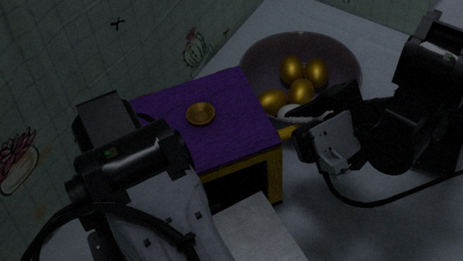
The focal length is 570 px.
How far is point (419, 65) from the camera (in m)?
0.628
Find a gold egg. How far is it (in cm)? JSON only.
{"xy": [312, 71], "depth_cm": 99.4}
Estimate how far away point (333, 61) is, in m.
1.032
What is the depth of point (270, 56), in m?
1.043
